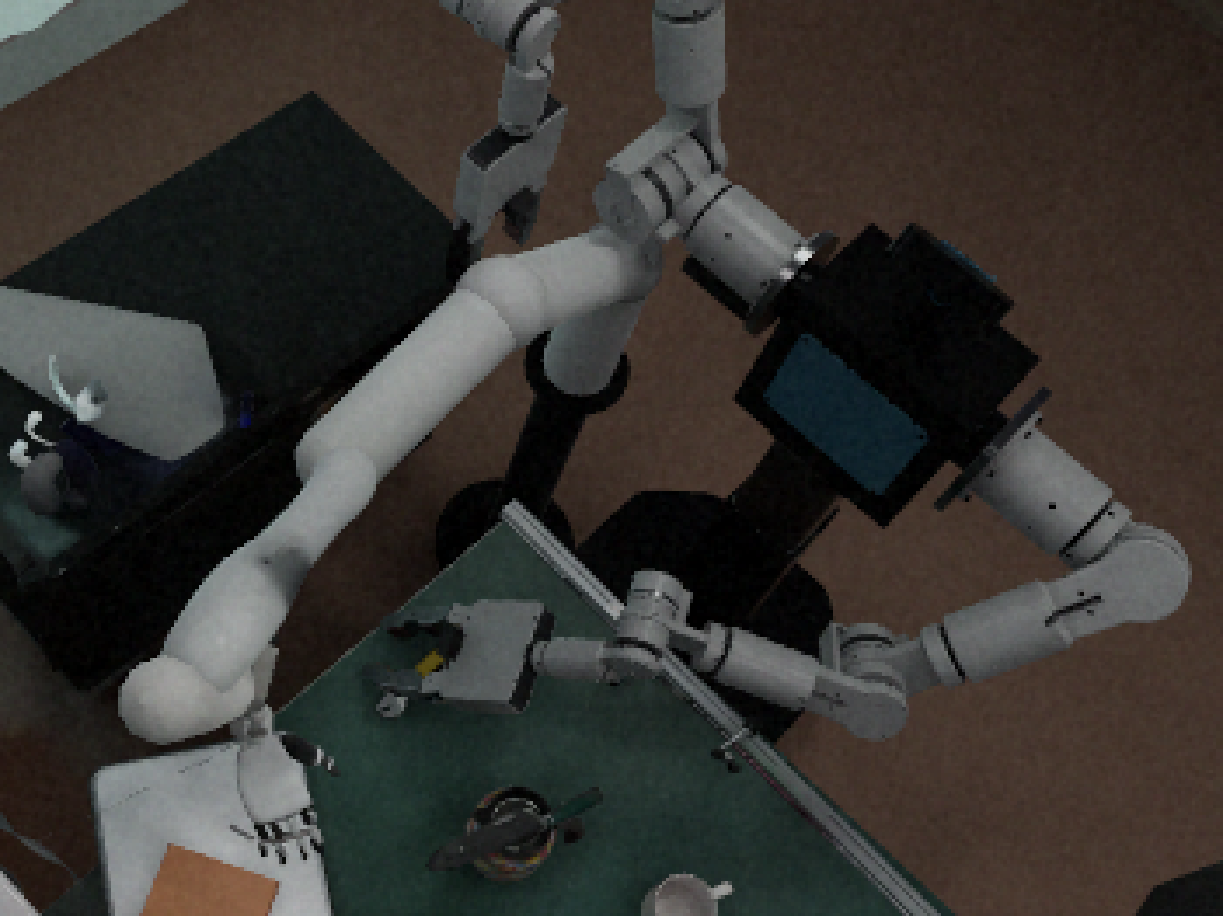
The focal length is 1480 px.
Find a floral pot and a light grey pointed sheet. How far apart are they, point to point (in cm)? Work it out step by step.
Floral pot: pixel (500, 865), depth ≈ 199.6 cm
Light grey pointed sheet: pixel (172, 405), depth ≈ 228.5 cm
Offset in the image plane ≈ 80.7 cm
Depth offset = 228.5 − 199.6 = 28.9 cm
Straight-line distance = √(offset in the image plane² + depth offset²) = √(80.7² + 28.9²) = 85.7 cm
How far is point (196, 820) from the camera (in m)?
2.03
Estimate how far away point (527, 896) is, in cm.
207.0
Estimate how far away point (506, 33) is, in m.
1.65
